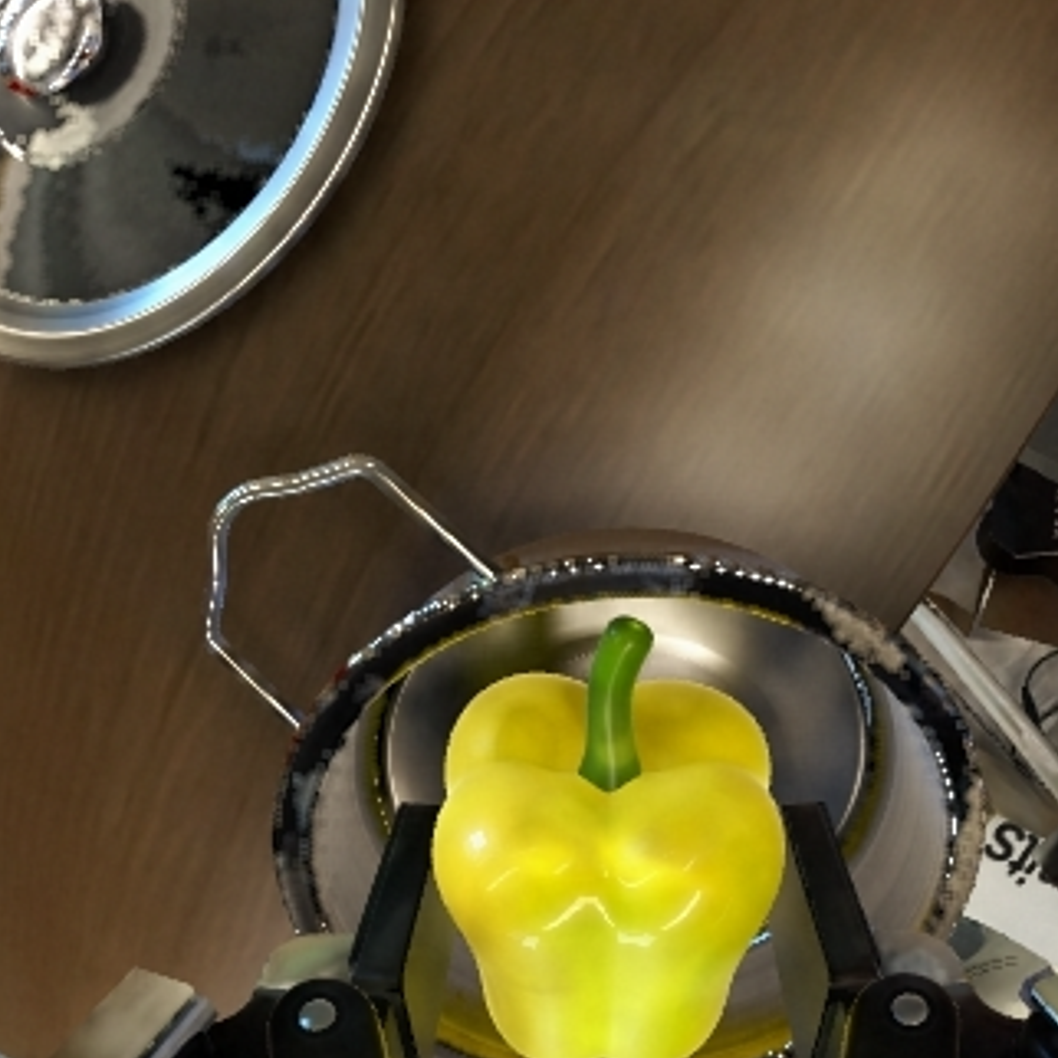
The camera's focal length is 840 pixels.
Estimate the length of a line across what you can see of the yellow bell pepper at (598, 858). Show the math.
Physical size ≈ 4.1 cm
Edges: (453, 919), (768, 789)
Size in the image = √((768 − 453)² + (919 − 789)²) = 341 px
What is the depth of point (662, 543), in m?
0.107
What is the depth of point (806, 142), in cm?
9.5
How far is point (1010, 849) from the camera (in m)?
0.798
